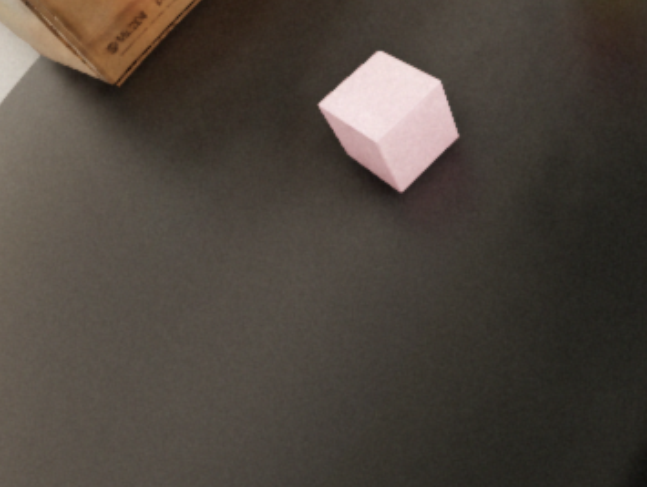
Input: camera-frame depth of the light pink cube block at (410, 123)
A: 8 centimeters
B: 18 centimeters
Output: B
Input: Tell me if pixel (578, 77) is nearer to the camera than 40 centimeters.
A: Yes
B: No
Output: A
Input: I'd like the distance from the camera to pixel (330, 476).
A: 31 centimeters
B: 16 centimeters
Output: B
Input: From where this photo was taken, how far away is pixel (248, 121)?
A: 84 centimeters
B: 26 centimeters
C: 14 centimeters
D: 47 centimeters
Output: B
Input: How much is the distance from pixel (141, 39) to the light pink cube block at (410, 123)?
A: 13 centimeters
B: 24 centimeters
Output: B
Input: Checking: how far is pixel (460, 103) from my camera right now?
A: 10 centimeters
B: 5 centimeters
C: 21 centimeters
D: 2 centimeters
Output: C
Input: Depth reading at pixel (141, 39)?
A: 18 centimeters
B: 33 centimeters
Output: B
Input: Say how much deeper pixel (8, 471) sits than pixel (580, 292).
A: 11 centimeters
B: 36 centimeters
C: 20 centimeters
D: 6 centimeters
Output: D
